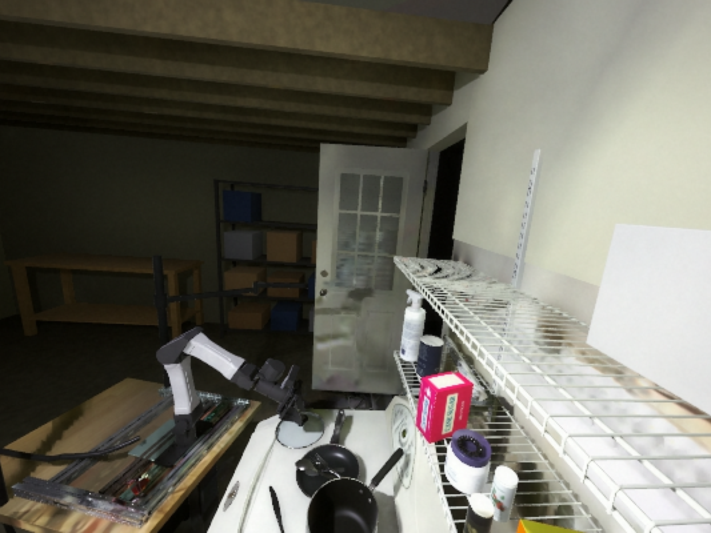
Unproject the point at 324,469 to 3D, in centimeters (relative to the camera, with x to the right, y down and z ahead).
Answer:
(-9.5, 69.1, 97.3)

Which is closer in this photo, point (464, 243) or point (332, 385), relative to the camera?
point (464, 243)

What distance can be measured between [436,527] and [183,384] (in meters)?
0.898

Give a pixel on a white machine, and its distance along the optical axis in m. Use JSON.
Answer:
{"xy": [239, 499], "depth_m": 0.925}

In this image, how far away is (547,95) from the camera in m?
0.764

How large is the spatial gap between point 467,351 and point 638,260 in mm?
924

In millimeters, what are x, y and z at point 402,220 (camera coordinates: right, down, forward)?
(375, -350, 2130)

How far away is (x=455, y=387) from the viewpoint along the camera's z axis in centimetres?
70.4

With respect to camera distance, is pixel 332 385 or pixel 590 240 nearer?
pixel 590 240

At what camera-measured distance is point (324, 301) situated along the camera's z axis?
7.685 ft

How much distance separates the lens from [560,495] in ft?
2.136

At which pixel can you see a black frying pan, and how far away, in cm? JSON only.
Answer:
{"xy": [344, 456], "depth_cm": 101.2}

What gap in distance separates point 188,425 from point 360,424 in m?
0.629

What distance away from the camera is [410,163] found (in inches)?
80.43

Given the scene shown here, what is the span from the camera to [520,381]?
825 millimetres

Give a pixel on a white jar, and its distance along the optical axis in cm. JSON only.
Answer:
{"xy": [454, 468], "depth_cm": 59.0}

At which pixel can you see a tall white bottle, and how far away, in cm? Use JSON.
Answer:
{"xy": [410, 335], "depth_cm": 106.9}

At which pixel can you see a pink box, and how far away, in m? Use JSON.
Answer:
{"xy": [446, 401], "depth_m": 0.697}

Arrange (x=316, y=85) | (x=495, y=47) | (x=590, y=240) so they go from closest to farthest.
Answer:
(x=590, y=240), (x=495, y=47), (x=316, y=85)

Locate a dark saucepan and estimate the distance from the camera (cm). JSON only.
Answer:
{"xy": [356, 508], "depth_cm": 82.9}

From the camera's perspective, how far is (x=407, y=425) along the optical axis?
1025mm

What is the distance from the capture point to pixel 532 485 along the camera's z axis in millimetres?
750

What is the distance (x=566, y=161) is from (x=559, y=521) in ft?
2.939
